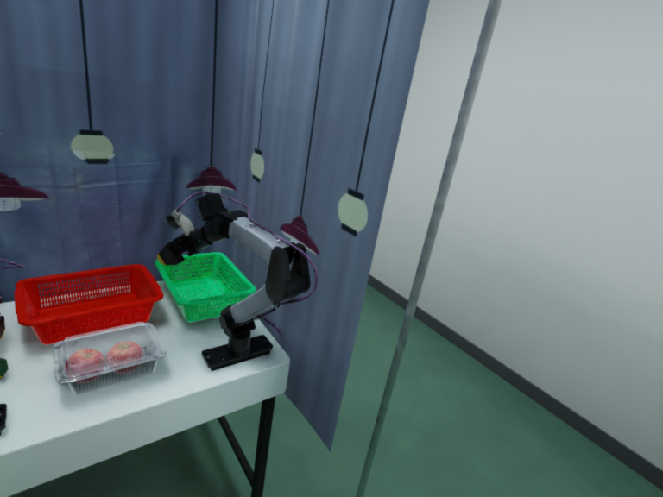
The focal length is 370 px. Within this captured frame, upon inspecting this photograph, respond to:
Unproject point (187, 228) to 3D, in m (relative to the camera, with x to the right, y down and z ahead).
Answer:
(-0.406, -0.057, 1.044)

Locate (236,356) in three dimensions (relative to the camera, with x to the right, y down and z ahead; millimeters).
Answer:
(-271, 310, 1058)

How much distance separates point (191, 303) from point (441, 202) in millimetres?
797

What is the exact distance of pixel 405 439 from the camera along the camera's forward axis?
1826 millimetres

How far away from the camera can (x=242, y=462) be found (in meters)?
1.42

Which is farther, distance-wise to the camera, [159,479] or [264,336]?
[159,479]

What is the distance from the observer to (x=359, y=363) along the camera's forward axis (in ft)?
7.58

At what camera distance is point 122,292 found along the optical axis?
1279 mm

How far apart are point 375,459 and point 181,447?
0.87 m

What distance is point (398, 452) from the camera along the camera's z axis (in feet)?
5.74

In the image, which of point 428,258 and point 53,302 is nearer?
point 428,258

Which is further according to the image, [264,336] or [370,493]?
[370,493]

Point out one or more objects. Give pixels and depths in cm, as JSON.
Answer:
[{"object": "red plastic basket", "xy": [98, 311], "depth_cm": 102.9}, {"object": "green plastic basket", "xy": [214, 279], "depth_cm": 149.5}]

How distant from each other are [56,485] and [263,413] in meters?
0.90

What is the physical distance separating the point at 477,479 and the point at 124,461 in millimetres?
1533

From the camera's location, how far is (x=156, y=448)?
1579mm

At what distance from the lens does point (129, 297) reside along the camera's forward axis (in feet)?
4.21

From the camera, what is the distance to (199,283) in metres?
1.45
